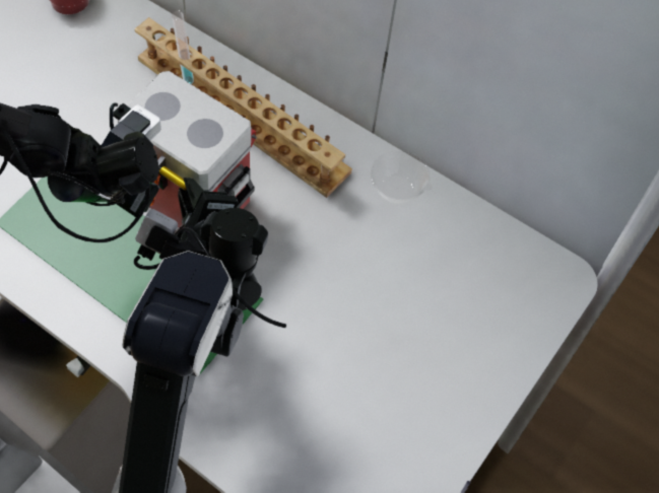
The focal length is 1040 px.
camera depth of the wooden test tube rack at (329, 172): 5 feet
